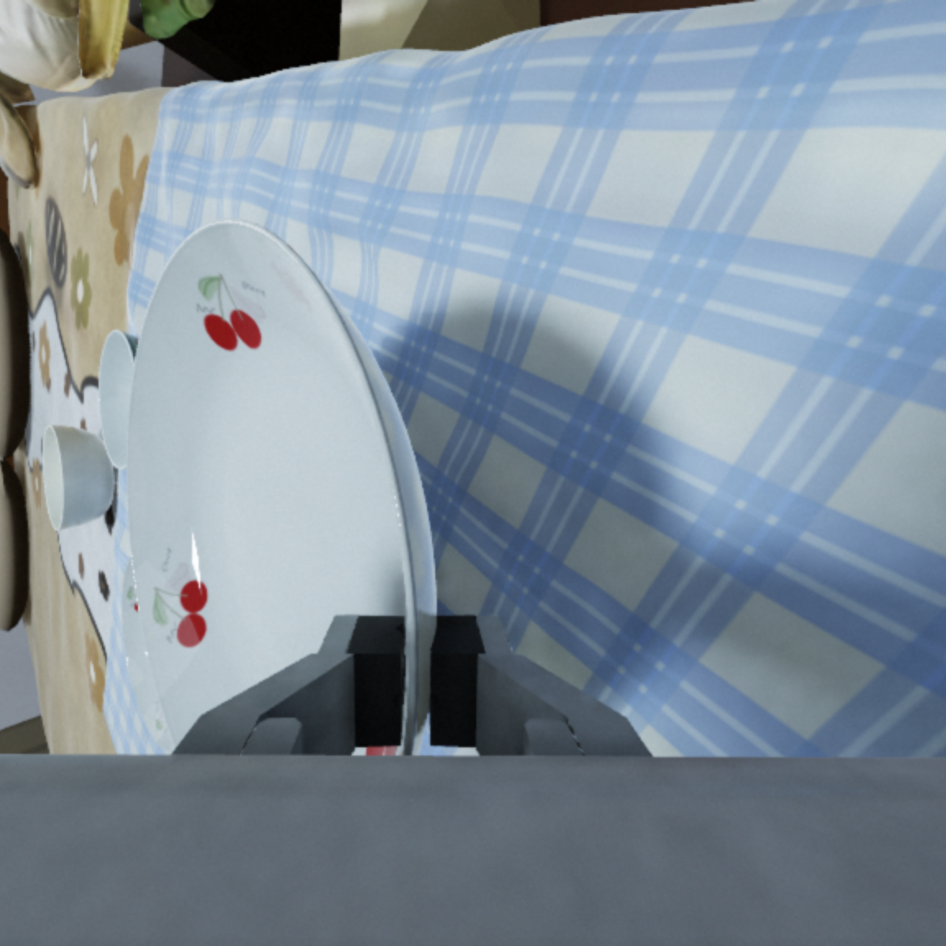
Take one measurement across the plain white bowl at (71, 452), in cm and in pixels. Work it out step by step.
Actual size ≈ 12.7 cm
Opposite edges: (74, 427), (83, 525)
Apparent size = √((83 - 74)² + (525 - 427)²) = 98 px
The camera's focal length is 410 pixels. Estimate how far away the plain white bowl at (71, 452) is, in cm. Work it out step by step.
Depth = focal length × actual size / apparent size = 410 × 12.7 / 98 = 53.1 cm
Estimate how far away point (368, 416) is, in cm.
10.6
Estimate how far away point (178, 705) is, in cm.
17.3
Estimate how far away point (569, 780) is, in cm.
3.6
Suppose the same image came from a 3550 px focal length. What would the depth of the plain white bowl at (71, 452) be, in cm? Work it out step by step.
Depth = focal length × actual size / apparent size = 3550 × 12.7 / 98 = 460.1 cm
